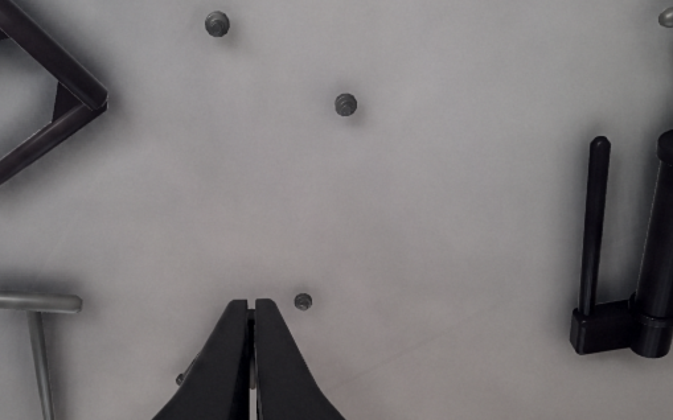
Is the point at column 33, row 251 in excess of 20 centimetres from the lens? no
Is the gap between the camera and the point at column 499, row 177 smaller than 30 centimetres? yes
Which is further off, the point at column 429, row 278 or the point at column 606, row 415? the point at column 606, row 415
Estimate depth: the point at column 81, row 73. about 10.0 centimetres
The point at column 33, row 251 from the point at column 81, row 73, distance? about 4.6 centimetres
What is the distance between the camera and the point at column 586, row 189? about 13.1 centimetres
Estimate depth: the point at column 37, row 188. about 11.6 centimetres
